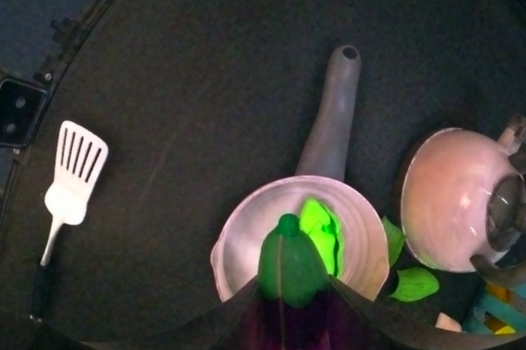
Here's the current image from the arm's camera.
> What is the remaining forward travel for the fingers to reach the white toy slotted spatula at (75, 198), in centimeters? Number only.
5.7
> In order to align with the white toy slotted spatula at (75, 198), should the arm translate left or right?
left
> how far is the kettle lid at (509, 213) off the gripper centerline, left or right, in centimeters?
14.8 to the right
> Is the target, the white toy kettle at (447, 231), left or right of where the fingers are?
right
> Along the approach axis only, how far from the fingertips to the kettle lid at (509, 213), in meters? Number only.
0.040
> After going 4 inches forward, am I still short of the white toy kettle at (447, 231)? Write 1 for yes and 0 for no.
0
